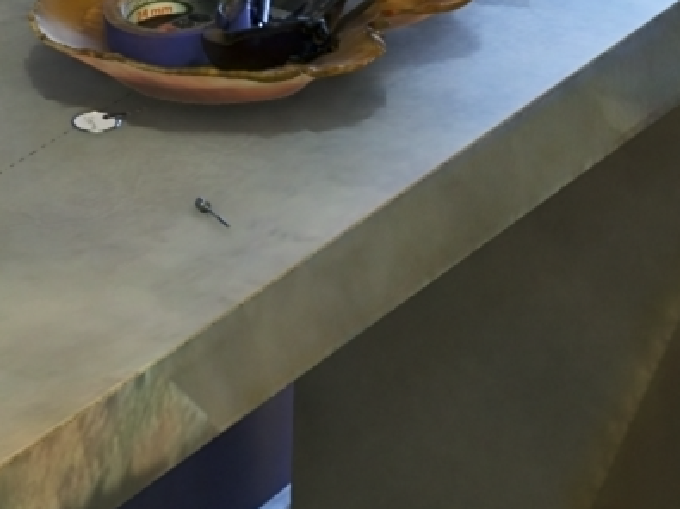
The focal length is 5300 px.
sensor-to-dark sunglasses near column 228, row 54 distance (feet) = 11.2
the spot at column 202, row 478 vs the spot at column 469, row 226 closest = spot at column 469, row 226
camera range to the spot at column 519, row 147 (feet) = 11.4
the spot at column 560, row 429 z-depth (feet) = 13.6
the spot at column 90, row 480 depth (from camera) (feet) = 10.2
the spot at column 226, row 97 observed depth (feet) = 11.3
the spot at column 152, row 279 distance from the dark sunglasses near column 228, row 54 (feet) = 0.8
